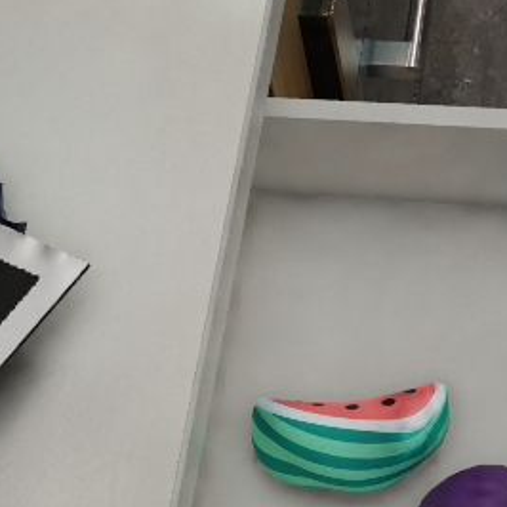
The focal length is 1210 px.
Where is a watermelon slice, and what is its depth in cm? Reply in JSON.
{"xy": [378, 446], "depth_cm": 67.8}
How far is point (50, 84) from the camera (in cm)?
66.6
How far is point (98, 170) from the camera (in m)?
0.640
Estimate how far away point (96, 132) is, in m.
0.649
